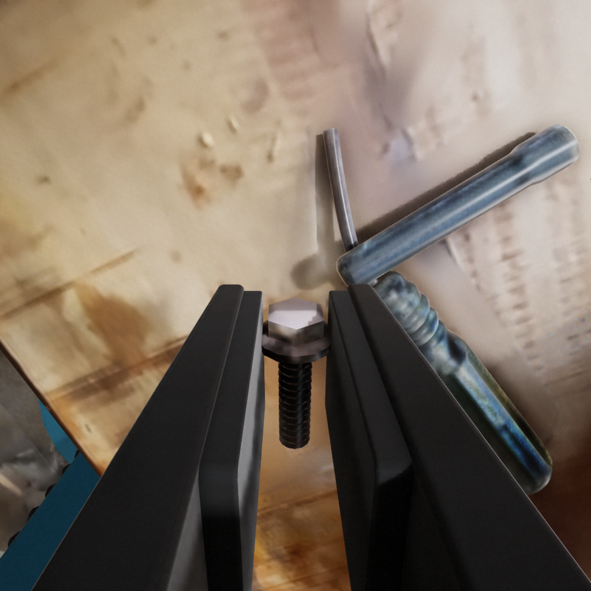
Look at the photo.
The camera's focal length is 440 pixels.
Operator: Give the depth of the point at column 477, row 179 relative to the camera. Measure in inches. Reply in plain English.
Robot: 5.4 inches, roughly.
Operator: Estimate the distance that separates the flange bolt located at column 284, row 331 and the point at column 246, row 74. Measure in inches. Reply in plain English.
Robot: They're about 4.4 inches apart.
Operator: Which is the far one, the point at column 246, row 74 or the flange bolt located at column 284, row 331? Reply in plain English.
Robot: It's the point at column 246, row 74.
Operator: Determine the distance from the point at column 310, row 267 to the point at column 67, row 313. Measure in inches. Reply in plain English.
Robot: Estimated: 4.0 inches.
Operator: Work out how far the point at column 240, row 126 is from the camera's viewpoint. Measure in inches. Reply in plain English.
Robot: Somewhere near 5.9 inches.
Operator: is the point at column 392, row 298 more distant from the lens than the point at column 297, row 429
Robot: yes
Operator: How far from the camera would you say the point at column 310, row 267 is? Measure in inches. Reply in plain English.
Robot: About 6.6 inches.
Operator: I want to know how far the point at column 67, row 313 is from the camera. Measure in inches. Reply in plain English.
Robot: 7.1 inches from the camera.
